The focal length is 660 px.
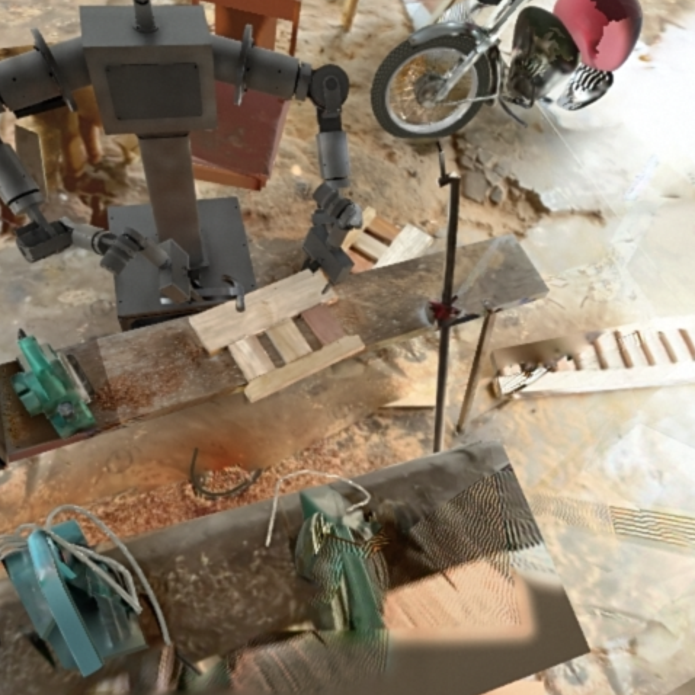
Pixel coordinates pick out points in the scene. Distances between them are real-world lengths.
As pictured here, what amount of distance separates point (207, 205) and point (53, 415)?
117.2cm

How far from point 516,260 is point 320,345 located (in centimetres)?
84.4

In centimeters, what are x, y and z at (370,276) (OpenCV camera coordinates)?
(8.1, -24.9, 231.8)

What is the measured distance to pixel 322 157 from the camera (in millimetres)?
2071

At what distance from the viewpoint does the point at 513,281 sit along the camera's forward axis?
238.9 cm

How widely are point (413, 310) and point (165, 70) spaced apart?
3.455 ft

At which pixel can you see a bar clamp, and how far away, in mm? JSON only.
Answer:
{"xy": [445, 308], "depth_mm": 2217}

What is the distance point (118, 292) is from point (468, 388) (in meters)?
1.388

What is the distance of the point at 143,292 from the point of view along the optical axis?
2491mm

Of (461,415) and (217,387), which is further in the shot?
(461,415)

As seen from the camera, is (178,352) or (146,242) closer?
(146,242)

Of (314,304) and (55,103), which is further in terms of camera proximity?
(314,304)

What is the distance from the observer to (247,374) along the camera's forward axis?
2039mm

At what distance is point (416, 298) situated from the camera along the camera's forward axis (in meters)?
2.295

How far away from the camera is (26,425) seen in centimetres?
190.6

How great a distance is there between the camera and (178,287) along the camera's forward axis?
1824 millimetres

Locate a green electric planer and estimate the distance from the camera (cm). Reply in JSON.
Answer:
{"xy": [64, 381], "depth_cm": 188.9}

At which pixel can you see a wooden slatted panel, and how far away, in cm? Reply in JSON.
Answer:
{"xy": [227, 333], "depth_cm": 210.1}

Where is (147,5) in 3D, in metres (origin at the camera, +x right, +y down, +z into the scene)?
(-0.511, -0.878, 1.729)

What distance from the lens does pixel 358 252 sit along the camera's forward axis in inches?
119.37

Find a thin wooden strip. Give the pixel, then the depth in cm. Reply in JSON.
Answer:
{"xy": [465, 410], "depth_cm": 269.2}
